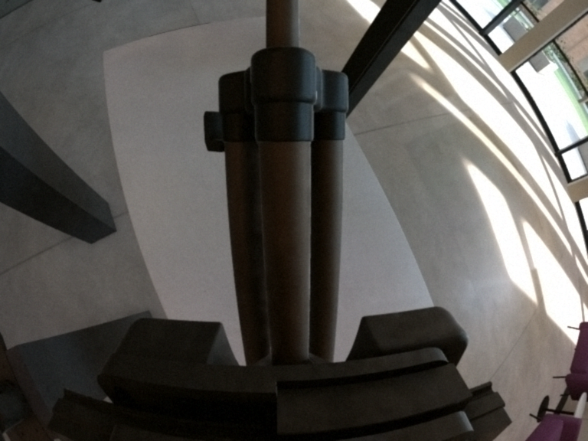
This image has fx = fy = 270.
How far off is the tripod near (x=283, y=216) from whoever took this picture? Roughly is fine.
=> 4 inches
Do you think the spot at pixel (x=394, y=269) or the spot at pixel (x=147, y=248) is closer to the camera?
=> the spot at pixel (x=147, y=248)
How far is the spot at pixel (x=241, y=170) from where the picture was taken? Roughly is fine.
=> 5 inches
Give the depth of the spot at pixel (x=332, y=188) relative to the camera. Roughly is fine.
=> 5 inches
